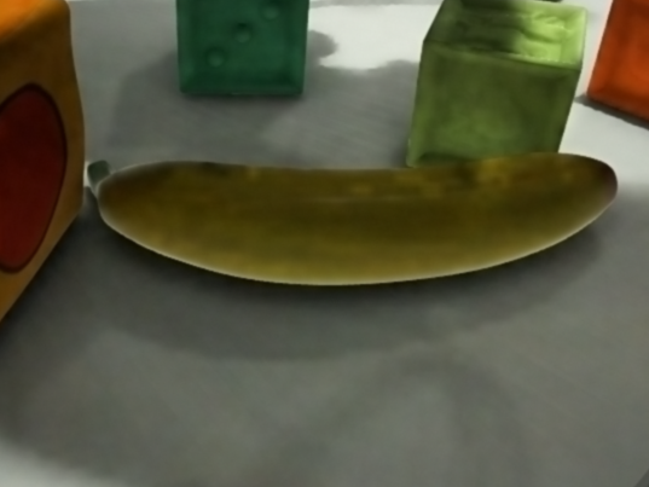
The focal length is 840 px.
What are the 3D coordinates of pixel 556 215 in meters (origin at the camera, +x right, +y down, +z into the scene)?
(0.073, -0.009, 0.266)

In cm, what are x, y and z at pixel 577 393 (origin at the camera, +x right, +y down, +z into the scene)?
(7.1, 4.2, 23.8)

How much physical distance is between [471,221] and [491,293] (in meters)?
0.029

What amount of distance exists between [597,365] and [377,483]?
0.080m

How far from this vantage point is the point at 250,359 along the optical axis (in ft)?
0.784

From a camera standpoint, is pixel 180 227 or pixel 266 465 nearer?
pixel 266 465

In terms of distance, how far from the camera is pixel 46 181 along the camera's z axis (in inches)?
9.56

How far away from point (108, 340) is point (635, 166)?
0.217 metres

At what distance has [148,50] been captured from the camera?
1.285 ft

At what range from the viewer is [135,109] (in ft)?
1.138

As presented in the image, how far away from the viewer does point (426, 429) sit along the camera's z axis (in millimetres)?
224

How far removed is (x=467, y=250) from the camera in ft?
0.839

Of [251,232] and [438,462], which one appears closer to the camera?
[438,462]

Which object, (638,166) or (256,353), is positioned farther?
(638,166)

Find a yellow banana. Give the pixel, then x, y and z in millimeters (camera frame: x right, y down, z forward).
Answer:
(289,247), at (-10, 1, 243)

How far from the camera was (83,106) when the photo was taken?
0.346m

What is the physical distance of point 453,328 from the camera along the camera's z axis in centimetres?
25.5

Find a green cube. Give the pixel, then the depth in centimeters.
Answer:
[259, 41], 35.0 centimeters

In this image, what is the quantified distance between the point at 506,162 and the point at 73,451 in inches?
6.10
